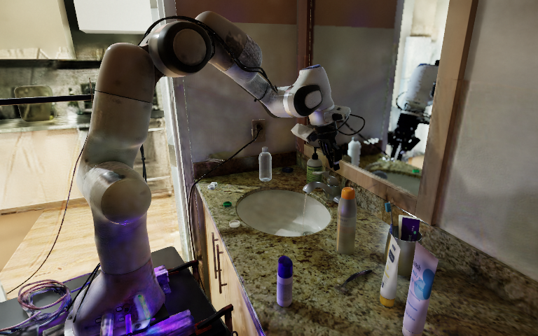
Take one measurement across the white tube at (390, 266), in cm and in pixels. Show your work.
Physical span ≈ 14.4 cm
Opposite edges: (387, 298), (393, 236)
Span in the image = √((393 − 387)² + (298 − 236)²) = 62 px
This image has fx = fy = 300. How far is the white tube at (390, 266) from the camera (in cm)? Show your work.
Distance = focal length × physical span / span in the image = 300 × 14.4 / 62 = 69.7 cm
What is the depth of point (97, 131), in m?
0.587
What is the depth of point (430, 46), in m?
0.798
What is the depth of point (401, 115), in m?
0.923
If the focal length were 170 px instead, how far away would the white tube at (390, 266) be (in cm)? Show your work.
Distance = focal length × physical span / span in the image = 170 × 14.4 / 62 = 39.5 cm
